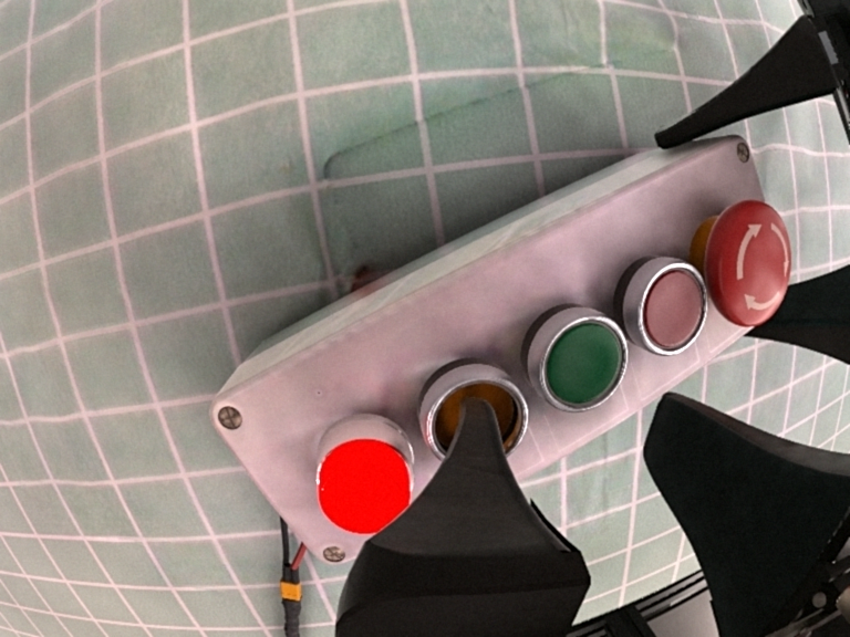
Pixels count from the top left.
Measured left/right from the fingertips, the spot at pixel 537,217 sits 0.2 inches to the left.
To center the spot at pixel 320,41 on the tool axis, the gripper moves 3.1 inches to the left and 4.6 inches up.
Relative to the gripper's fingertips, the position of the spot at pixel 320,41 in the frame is higher.
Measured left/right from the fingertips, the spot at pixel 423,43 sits 1.5 inches to the left.
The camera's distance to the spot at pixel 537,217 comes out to 4.9 inches.
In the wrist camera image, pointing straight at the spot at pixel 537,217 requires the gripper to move up.
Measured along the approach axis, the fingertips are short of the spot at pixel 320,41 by 3.1 inches.
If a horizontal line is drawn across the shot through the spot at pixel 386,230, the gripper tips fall below it.
